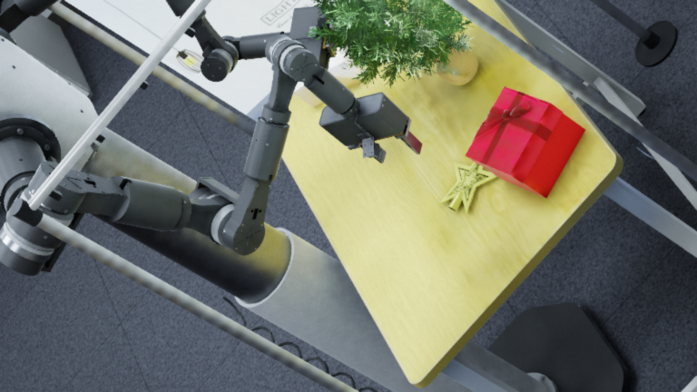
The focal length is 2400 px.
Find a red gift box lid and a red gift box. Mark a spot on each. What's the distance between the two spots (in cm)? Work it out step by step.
Red gift box lid: at (524, 125), depth ≈ 442.7 cm
Red gift box: at (543, 185), depth ≈ 444.0 cm
Difference across the image ≈ 11.6 cm
Depth difference = 444.0 - 442.7 = 1.3 cm
Distance = √(difference across the image² + depth difference²) = √(11.6² + 1.3²) = 11.7 cm
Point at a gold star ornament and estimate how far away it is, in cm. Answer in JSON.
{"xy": [476, 168], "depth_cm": 463.7}
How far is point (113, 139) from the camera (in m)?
4.578
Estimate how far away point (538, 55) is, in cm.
409.5
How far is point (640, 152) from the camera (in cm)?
548.3
